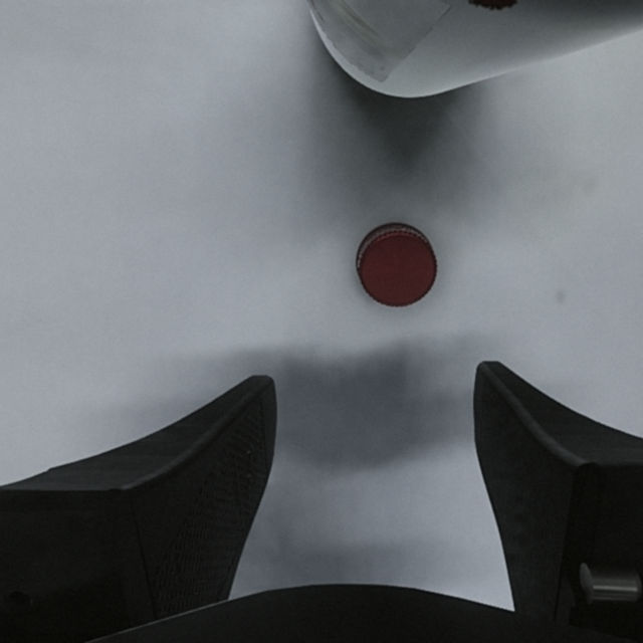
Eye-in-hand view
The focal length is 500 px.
how far do the fingers have to go forward to get to the point at column 78, row 284
Report lengths in mm.
Answer: 64 millimetres
Is the point at column 597, row 341 within a radius of 50 millimetres around the gripper fingertips?
Answer: No
How far must I translate sideways so my jaws align with the point at column 78, row 284 (mm)?
Answer: Left: 114 millimetres
